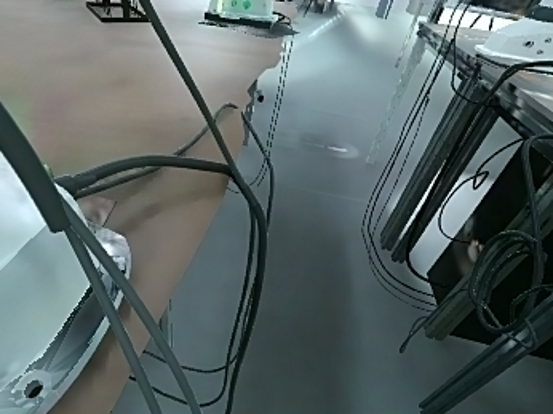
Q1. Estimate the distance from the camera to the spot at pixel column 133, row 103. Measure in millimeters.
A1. approx. 431 millimetres

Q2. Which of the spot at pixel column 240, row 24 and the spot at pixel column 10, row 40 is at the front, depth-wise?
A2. the spot at pixel column 10, row 40

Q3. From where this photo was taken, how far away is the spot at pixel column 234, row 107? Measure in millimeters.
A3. approx. 476 millimetres

